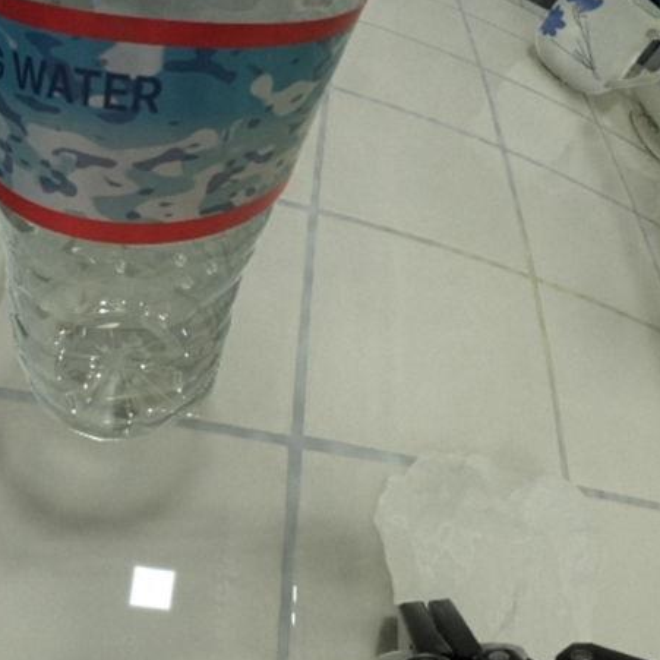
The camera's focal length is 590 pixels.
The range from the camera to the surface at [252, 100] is 7.7 cm.
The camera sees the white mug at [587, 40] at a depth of 41.0 cm.
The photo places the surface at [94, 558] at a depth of 14.7 cm.
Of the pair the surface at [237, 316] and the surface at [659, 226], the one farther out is the surface at [659, 226].
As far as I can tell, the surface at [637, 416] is 25.4 cm from the camera.
